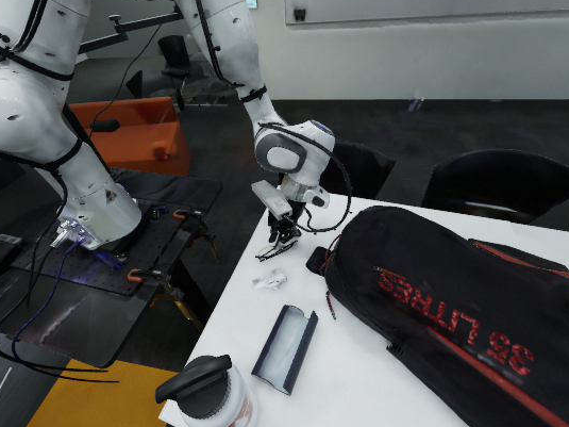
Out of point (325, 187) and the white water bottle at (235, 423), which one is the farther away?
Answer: Point (325, 187), it's more distant.
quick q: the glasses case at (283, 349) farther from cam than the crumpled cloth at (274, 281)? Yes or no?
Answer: no
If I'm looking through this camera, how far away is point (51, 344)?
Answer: Estimated at 20.3 inches.
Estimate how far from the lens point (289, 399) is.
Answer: About 19.8 inches.
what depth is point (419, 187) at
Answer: 80.3 inches or so.
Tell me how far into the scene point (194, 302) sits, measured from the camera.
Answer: 37.3 inches.
